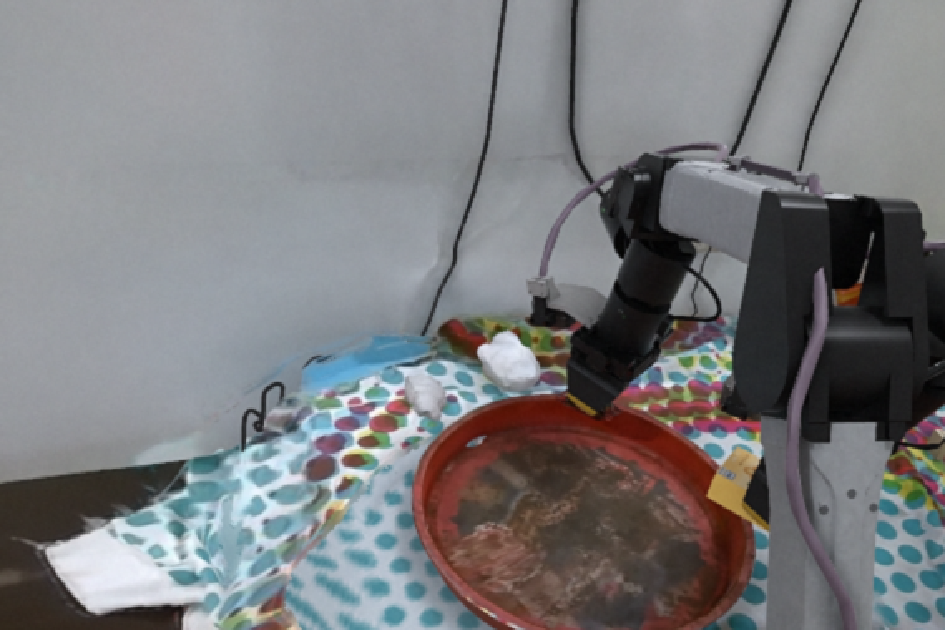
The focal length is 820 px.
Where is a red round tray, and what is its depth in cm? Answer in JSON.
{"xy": [568, 501], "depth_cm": 84.3}
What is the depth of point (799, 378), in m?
0.44
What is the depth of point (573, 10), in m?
0.82
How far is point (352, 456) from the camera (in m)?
0.82
